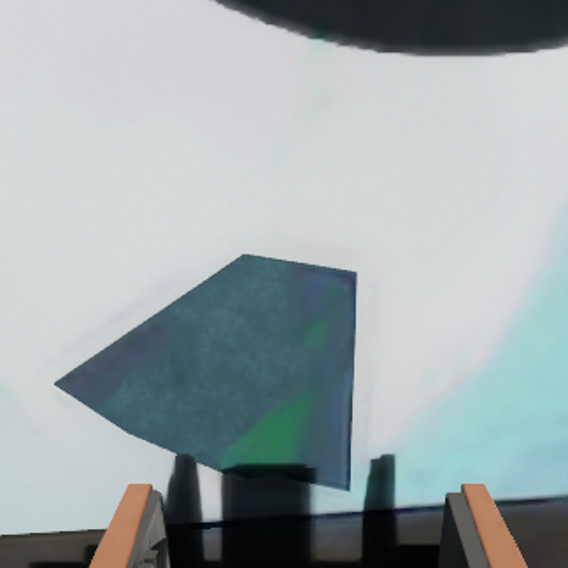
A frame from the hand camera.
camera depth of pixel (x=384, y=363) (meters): 0.202
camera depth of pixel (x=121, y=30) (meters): 0.171
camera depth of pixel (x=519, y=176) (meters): 0.182
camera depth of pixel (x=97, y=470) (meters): 0.217
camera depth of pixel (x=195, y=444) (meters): 0.210
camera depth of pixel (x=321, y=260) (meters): 0.191
